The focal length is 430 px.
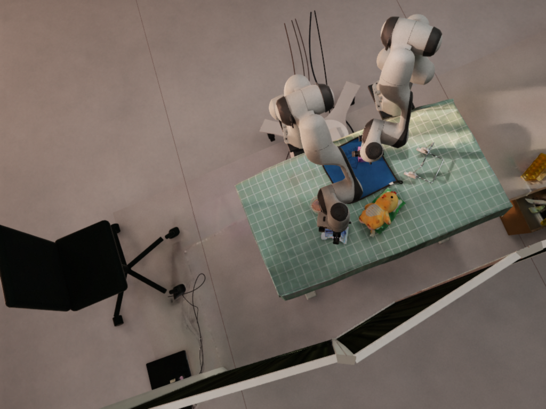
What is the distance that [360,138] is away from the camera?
193.7cm

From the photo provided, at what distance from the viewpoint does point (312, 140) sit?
1.548 m

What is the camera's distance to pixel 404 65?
154.7cm

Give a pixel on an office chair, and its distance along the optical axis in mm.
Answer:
(53, 271), 2368 mm

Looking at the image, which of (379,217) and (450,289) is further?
(379,217)

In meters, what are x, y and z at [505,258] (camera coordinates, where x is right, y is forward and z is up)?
(0.507, 0.947, -0.118)

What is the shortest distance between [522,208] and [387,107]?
1130 mm

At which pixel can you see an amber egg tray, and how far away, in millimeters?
[534,169], 2763 millimeters

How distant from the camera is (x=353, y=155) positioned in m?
2.007

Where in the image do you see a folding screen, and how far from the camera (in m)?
(383,330), 1.180 m

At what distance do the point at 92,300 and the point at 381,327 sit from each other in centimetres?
168.8

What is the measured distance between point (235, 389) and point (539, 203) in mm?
2356

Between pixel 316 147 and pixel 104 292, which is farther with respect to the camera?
pixel 104 292

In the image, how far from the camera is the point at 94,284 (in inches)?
95.09

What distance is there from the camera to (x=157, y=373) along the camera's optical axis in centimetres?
269.3

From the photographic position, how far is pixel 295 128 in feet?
6.703

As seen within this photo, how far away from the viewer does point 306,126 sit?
5.025 feet

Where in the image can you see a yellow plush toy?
(377, 215)

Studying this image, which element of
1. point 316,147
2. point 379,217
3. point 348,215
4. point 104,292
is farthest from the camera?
point 104,292

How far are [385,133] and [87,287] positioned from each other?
5.868ft

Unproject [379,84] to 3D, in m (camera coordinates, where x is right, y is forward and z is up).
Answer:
(0.405, 1.647, 0.456)
